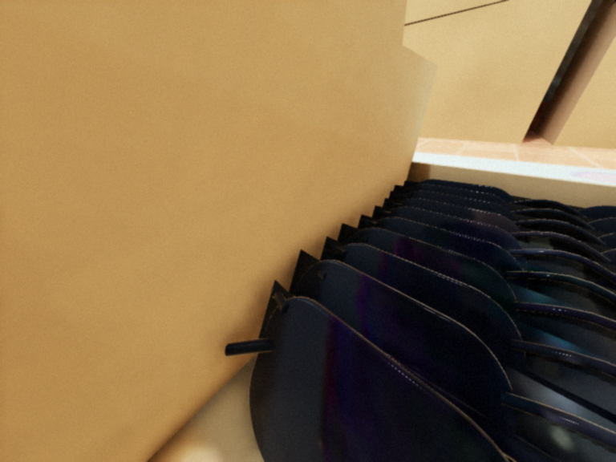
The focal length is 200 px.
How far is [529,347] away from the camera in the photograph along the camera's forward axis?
0.04 m

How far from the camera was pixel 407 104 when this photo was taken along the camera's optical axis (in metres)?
0.10

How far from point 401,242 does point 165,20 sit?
0.07 m

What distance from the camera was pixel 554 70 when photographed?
1.516ft

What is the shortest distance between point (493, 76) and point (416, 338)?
2.602ft

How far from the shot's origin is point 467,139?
60.9 centimetres

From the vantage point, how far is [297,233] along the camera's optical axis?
68mm

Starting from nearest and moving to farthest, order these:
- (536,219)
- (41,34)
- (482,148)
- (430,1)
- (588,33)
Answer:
(41,34)
(536,219)
(482,148)
(430,1)
(588,33)

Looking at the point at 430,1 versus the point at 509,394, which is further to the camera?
the point at 430,1

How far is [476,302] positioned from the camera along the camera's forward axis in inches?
1.82

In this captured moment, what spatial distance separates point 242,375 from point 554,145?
32.58 inches

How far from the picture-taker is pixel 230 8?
32mm

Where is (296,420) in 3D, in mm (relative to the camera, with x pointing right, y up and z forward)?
(-3, -43, 46)

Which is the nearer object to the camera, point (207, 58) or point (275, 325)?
point (207, 58)

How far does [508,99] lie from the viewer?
525mm

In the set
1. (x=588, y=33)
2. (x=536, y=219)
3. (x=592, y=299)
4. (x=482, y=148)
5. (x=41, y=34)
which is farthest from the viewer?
(x=588, y=33)

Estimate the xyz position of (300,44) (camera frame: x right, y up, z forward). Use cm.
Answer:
(-0.2, 4.1, 4.4)

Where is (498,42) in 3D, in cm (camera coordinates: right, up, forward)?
(47.4, 46.8, 49.9)

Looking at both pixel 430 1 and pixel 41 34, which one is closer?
pixel 41 34

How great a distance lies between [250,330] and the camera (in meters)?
0.07

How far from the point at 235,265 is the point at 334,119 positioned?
52 millimetres

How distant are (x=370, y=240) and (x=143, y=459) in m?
0.09

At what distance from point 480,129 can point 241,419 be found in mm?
814
